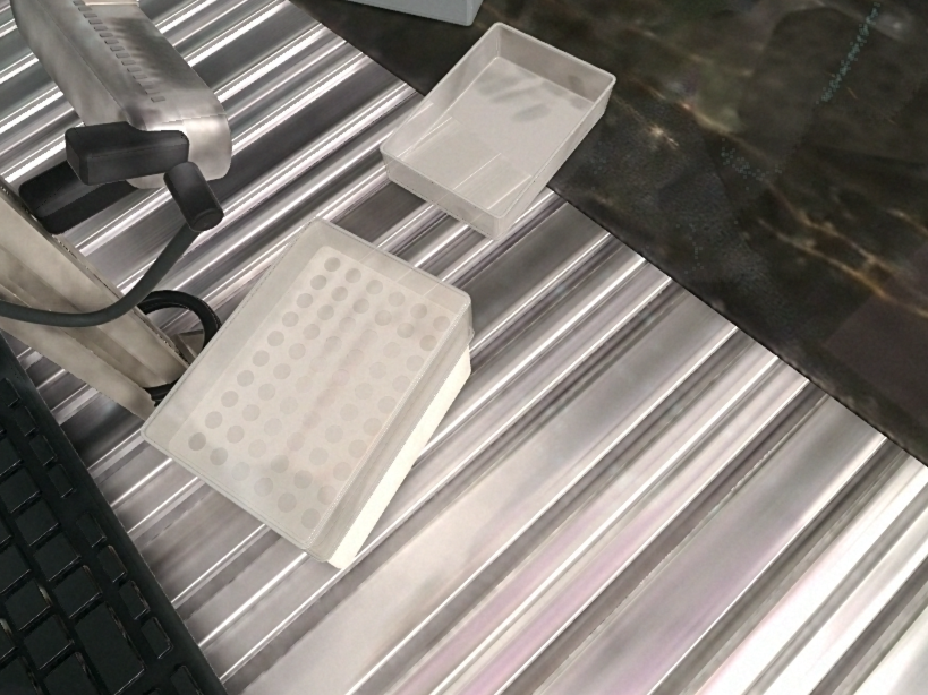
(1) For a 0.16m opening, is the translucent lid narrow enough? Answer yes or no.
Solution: yes
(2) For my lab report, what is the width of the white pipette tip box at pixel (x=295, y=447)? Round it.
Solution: 0.10m
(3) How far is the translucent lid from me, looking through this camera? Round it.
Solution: 0.39m
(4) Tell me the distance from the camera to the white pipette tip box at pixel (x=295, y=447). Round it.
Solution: 0.24m
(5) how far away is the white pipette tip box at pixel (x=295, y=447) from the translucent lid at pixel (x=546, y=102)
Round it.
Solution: 0.27m
